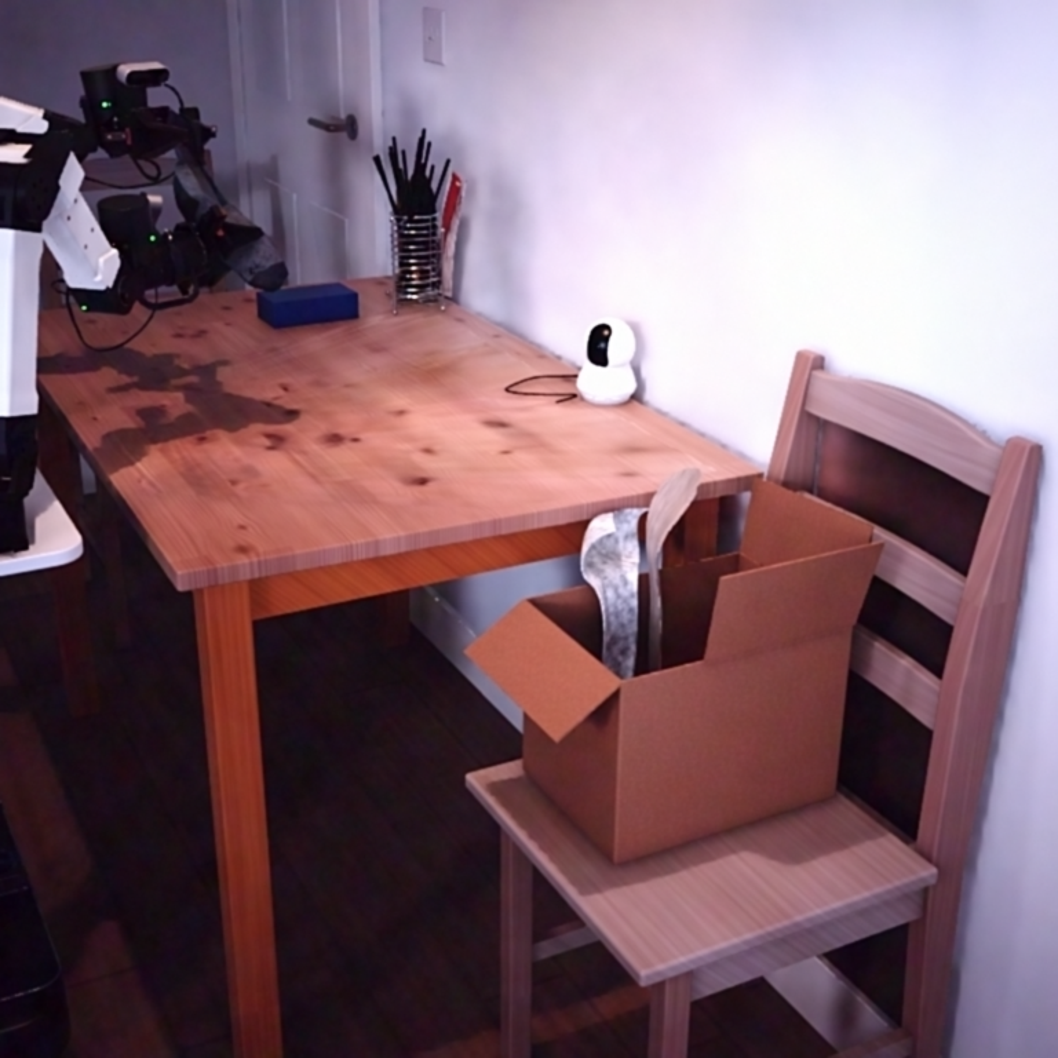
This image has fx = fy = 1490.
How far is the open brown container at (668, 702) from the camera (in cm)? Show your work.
Real size ≈ 43.6 cm
Opposite edges: (529, 776), (863, 600)
Size in the image = √((863 - 529)² + (776 - 600)²) = 378 px
Distance = focal length × real size / size in the image = 1490 × 43.6 / 378 = 171.9 cm
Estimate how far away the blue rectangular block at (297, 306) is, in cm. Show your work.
Real size ≈ 16.9 cm
Opposite edges: (257, 311), (357, 299)
Size in the image = √((357 - 257)² + (311 - 299)²) = 101 px
Distance = focal length × real size / size in the image = 1490 × 16.9 / 101 = 249.3 cm
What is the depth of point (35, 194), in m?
1.51
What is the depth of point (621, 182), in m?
2.10
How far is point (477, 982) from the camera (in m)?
2.09
